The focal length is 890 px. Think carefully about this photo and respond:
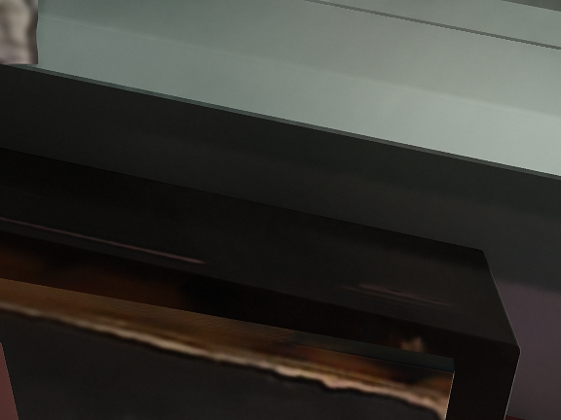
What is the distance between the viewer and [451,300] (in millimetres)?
695

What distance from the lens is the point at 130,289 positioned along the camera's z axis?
63.9 centimetres

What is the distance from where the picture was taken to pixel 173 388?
0.528m

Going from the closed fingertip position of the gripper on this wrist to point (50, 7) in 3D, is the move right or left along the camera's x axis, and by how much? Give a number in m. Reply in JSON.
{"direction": "left", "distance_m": 0.081}

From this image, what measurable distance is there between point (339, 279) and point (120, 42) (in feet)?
1.393

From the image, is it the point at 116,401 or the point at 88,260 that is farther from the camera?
the point at 88,260

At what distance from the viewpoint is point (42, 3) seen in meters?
0.302

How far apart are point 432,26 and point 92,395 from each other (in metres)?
0.340

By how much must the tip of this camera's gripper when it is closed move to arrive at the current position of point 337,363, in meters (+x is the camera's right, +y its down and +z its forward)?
(0.029, 0.067, 0.361)

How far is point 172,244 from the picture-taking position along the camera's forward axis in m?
0.706

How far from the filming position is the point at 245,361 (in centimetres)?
51.8

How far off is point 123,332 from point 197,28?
274 millimetres

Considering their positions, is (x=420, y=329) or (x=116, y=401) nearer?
(x=116, y=401)

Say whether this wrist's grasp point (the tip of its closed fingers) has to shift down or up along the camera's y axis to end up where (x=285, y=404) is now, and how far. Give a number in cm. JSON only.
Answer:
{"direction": "down", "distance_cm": 9.3}

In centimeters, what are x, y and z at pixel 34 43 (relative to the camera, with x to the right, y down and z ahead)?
(-8.2, -5.6, 30.0)

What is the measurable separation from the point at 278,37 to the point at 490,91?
0.234 ft

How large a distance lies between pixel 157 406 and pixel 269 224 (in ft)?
1.154

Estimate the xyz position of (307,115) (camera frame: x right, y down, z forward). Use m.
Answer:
(0.009, -0.031, 0.290)

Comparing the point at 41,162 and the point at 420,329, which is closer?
the point at 420,329

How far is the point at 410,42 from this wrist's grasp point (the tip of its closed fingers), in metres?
0.167

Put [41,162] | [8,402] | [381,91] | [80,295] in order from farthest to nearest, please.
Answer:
[41,162]
[80,295]
[381,91]
[8,402]

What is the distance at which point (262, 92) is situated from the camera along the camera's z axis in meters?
0.292

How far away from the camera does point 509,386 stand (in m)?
0.609

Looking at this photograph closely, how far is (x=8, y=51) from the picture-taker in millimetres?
300

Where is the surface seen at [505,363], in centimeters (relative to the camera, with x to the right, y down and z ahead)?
(15.4, 10.5, 60.6)

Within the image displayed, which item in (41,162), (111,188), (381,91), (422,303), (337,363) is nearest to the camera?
(381,91)

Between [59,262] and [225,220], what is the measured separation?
0.738 ft
